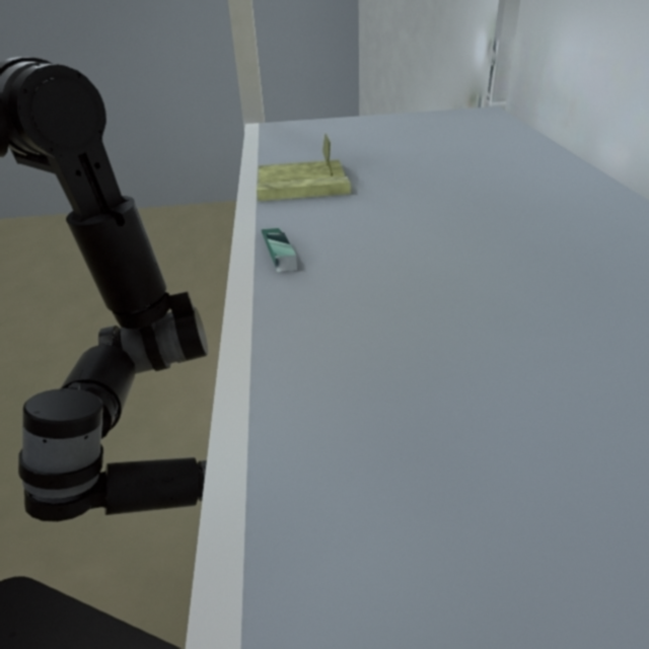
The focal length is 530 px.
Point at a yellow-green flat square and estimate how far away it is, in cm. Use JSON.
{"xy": [288, 177], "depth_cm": 73.5}
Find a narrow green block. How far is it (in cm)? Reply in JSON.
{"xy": [288, 258], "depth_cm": 51.9}
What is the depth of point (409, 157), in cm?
79.8
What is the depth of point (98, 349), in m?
0.67
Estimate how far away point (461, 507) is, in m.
0.29
